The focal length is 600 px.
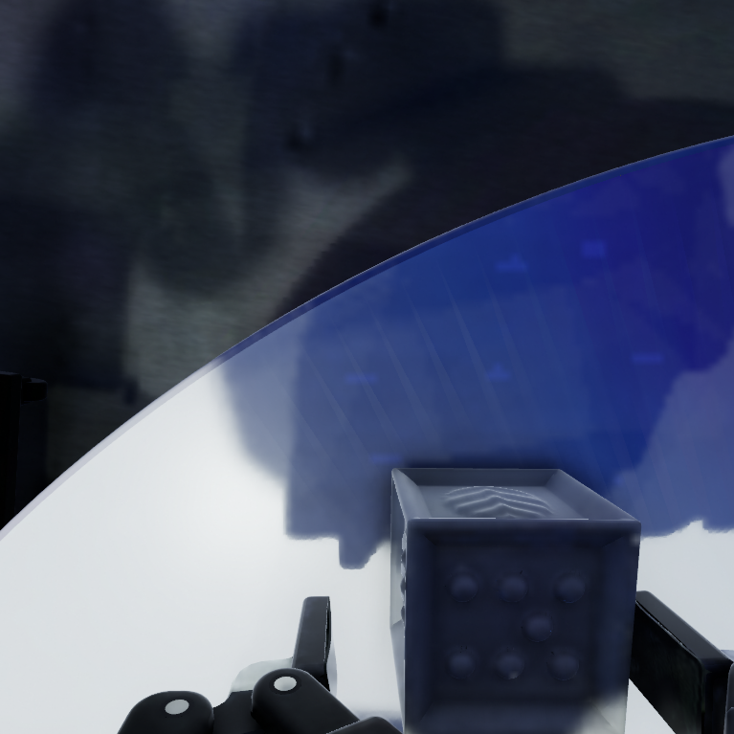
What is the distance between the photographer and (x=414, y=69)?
35.58 inches

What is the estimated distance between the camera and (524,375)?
0.188 meters

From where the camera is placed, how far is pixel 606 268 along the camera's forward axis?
0.611 ft

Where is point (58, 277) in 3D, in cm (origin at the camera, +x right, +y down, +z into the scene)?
(-46.5, -13.3, 91.1)

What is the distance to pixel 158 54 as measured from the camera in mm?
895

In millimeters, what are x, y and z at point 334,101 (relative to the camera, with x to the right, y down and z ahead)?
(-48, -381, 904)

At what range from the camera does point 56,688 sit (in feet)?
0.624

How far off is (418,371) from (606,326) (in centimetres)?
5.9

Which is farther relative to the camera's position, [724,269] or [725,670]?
[724,269]

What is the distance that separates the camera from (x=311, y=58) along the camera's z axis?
2.952ft

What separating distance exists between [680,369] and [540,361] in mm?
44

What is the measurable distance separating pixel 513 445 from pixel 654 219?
0.079 metres

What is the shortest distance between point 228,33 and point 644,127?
61.7cm

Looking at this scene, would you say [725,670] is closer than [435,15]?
Yes

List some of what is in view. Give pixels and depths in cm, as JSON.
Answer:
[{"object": "gray block", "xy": [522, 654], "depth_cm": 14.1}]

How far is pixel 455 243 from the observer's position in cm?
18.4

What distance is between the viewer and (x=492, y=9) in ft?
2.957

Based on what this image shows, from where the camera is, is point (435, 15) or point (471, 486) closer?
point (471, 486)
